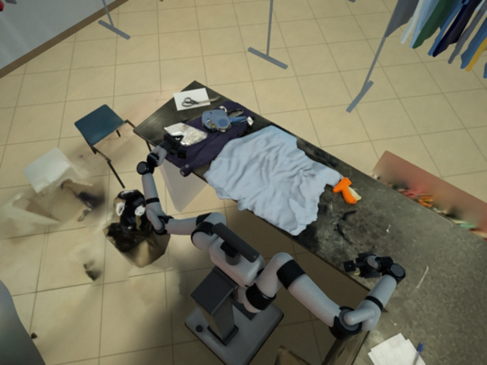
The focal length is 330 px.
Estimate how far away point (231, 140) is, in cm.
178.0
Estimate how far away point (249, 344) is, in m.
2.066
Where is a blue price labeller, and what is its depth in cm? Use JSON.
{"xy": [222, 122], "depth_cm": 179.0}
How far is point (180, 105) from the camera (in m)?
1.959
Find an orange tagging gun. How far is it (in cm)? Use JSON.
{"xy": [344, 187], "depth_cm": 165.2}
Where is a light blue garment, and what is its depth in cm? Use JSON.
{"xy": [284, 178], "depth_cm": 167.3}
